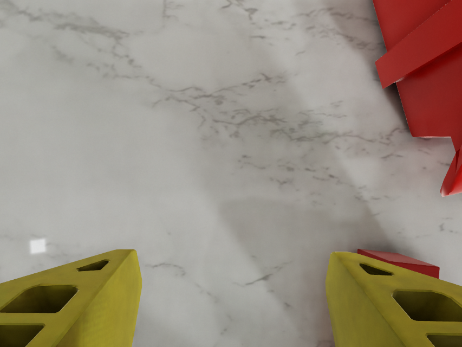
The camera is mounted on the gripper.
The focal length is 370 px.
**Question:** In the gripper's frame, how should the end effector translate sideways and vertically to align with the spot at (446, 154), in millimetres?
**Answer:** 99 millimeters right, 11 millimeters down

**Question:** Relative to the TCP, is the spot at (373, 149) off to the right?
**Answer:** yes

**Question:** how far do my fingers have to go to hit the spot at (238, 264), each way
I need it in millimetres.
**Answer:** 3 millimeters right, 52 millimeters down, 48 millimeters forward

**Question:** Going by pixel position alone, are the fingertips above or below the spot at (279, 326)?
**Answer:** above

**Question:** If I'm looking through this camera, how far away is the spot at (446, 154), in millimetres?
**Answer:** around 172 millimeters

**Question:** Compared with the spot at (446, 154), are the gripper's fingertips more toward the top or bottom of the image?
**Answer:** bottom

